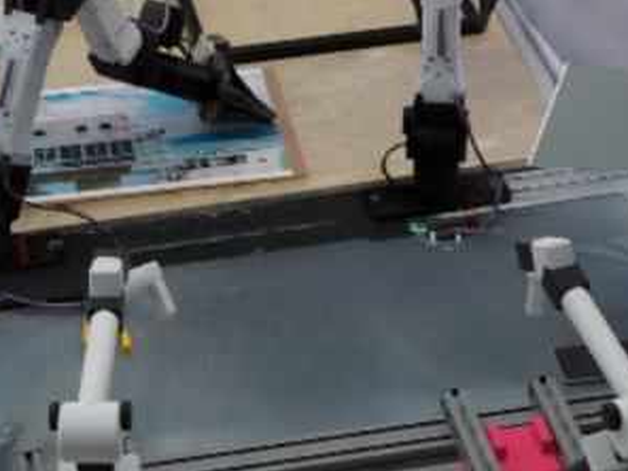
Query: Is point [217, 43] at a shallower depth than point [121, 397]? True or false?
Result: false
Query: Using depth, how far is point [130, 158] from point [192, 234]? Roughly is fine. Write numbers in words.
Result: twenty centimetres
Query: Need depth of point [130, 158] from the camera. Roughly is fine. Write numbers in words.
Result: three hundred fifty-two centimetres
Query: how far away is point [410, 147] from the camera in this shot
Roughly is fine. Write numbers in words.
Result: three hundred thirty-seven centimetres
